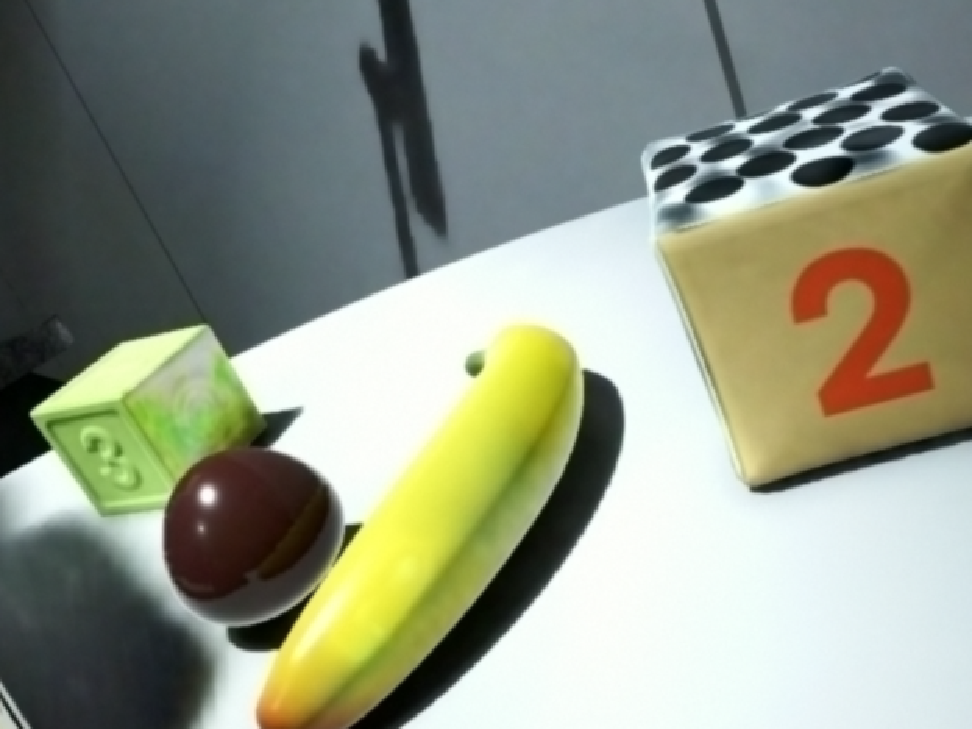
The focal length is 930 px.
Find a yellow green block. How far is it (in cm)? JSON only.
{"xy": [117, 401], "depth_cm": 34.7}
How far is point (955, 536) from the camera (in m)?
0.21
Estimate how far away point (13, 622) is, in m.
0.34
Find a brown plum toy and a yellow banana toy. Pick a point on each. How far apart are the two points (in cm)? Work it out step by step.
Brown plum toy: pixel (273, 529), depth ≈ 25.8 cm
Yellow banana toy: pixel (450, 547), depth ≈ 23.2 cm
Gap in the image plane ≈ 5.2 cm
Depth gap = 25.8 - 23.2 = 2.6 cm
Straight-line distance = sqrt(gap in the image plane^2 + depth gap^2) = sqrt(5.2^2 + 2.6^2) = 5.8 cm
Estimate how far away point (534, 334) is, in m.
0.31
